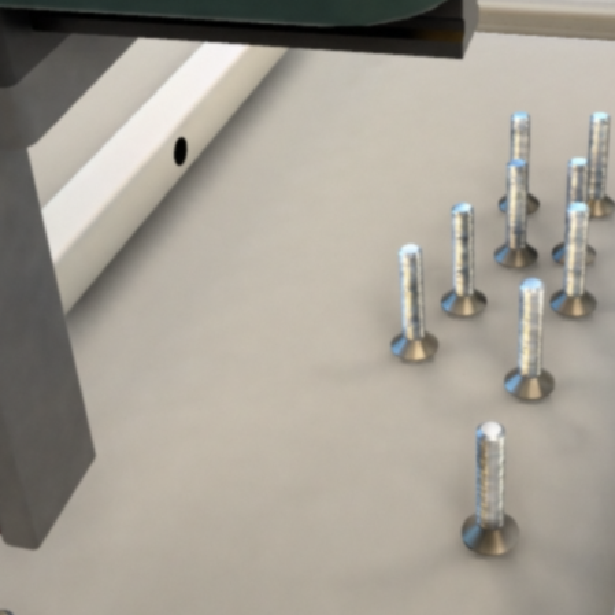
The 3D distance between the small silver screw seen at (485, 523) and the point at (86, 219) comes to 12.4 centimetres.
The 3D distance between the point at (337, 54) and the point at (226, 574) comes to 21.3 centimetres.
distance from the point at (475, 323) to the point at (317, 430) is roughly 4.7 centimetres
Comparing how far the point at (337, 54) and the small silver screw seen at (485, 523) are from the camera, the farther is the point at (337, 54).
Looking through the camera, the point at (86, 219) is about 27.3 centimetres away.
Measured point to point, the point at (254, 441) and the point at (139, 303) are 5.7 centimetres apart.
